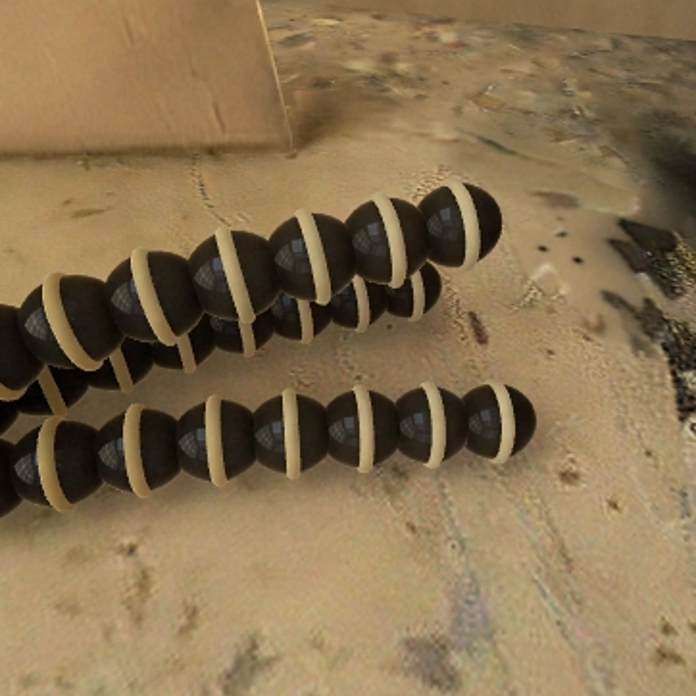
Distance of point 10,491 from the lens?

I'd say 182 mm.

Can you tell me whether point 247,343 or point 447,425 is closer to the camera?

Point 447,425 is nearer.

depth from camera for point 198,106

Roughly 335 mm.

Find the depth of point 6,41.

It's about 311 mm away.

How far is point 47,477 from me, looking through this camera?

177 mm or so.

I'd like to know the distance between point 6,41 and point 10,325.

The distance is about 218 mm.

